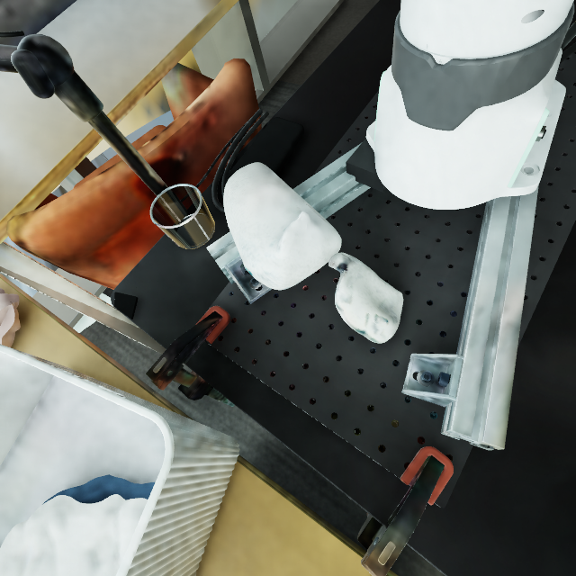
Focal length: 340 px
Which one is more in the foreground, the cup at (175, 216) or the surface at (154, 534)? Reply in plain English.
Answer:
The cup at (175, 216) and the surface at (154, 534) differ in depth, and the closer of them is the surface at (154, 534).
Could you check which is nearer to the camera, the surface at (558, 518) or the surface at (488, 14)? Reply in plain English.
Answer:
Comparing the surface at (558, 518) and the surface at (488, 14), the smaller distance from the camera belongs to the surface at (488, 14).
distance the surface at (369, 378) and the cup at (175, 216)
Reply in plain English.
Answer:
The segment joining the surface at (369, 378) and the cup at (175, 216) has a length of 340 mm.
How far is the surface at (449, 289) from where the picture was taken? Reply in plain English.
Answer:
The camera sees the surface at (449, 289) at a depth of 363 mm.
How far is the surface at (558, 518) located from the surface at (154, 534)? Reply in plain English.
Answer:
Taking depth into account, the surface at (558, 518) and the surface at (154, 534) are 312 mm apart.
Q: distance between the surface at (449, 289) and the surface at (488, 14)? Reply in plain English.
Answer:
The distance from the surface at (449, 289) to the surface at (488, 14) is 236 mm.
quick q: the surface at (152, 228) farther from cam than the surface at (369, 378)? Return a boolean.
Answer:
True
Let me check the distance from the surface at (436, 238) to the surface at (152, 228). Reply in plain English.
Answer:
The distance from the surface at (436, 238) to the surface at (152, 228) is 550 mm.
